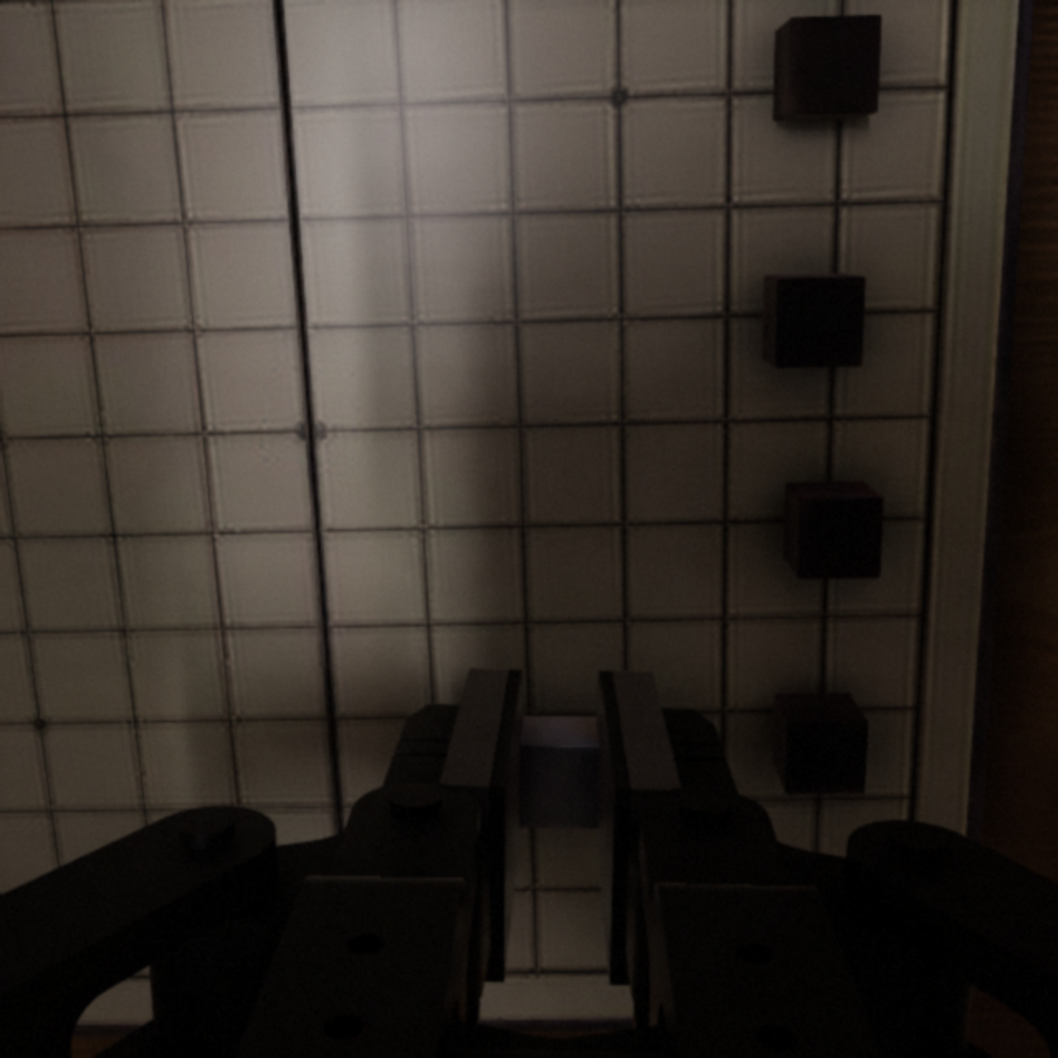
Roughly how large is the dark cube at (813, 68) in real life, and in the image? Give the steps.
Physical size ≈ 1.3 cm
Endpoints: (773, 68), (879, 68)
Size in the image = 879 - 773 = 106 px
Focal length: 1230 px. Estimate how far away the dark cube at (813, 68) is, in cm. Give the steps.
Distance = focal length * physical size / size in the image = 1230 * 1.3 / 106 = 15.1 cm
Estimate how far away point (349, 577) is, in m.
0.172
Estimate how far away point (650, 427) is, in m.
0.166
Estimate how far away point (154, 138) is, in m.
0.159
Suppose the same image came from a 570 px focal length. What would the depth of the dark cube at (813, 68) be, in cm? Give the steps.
Distance = focal length * physical size / size in the image = 570 * 1.3 / 106 = 7.0 cm
